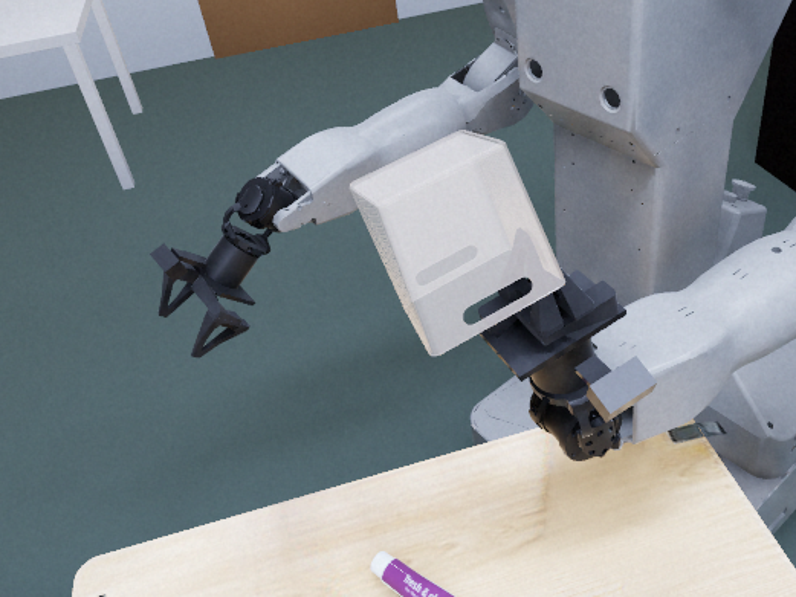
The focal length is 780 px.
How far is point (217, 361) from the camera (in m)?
2.061
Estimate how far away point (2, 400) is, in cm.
202.5
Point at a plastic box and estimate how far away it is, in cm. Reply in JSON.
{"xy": [463, 196], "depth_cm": 51.2}
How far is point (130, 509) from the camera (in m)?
1.718
